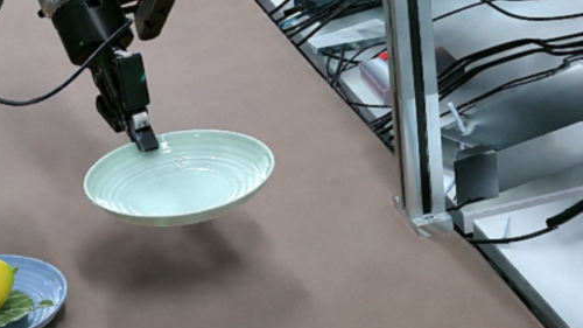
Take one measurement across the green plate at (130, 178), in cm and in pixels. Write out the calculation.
Physical size ≈ 19.6 cm
Edges: (85, 191), (274, 164)
Size in the image = sqrt((274 - 85)^2 + (191 - 164)^2) = 191 px
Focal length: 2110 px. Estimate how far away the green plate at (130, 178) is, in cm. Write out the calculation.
Depth = focal length * physical size / size in the image = 2110 * 19.6 / 191 = 216.5 cm
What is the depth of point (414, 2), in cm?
214.8
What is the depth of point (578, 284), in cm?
211.1
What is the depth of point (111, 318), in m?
2.15
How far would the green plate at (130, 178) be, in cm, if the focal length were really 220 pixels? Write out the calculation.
Depth = focal length * physical size / size in the image = 220 * 19.6 / 191 = 22.6 cm
